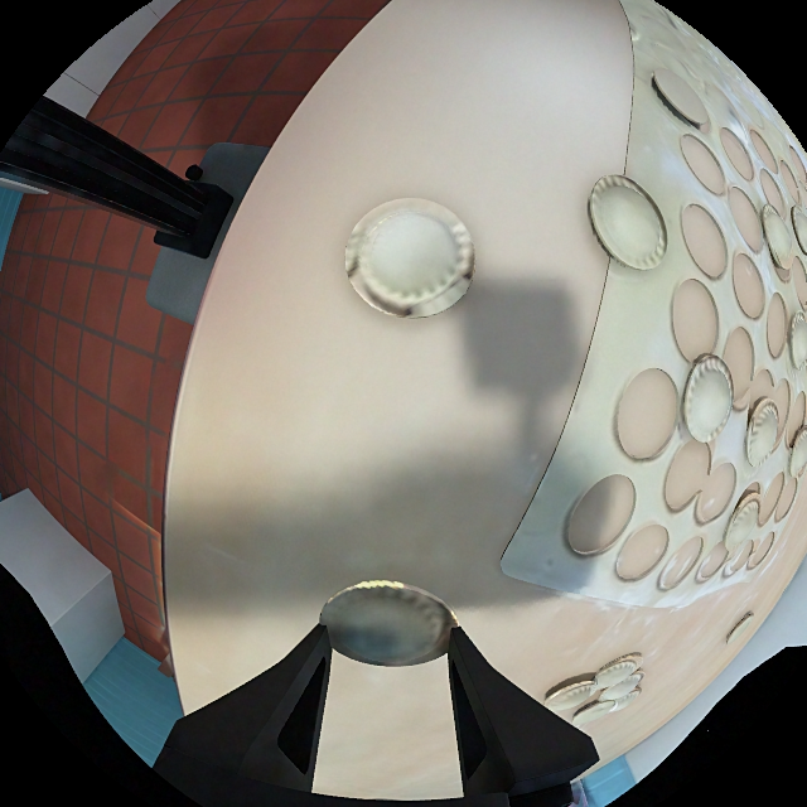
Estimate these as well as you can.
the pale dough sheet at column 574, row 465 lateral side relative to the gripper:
right
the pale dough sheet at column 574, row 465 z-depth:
13.1 cm
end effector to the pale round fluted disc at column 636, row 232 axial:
2.6 cm
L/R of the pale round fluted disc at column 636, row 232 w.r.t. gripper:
right
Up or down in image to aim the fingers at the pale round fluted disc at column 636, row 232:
up
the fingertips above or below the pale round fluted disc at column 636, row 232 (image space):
below
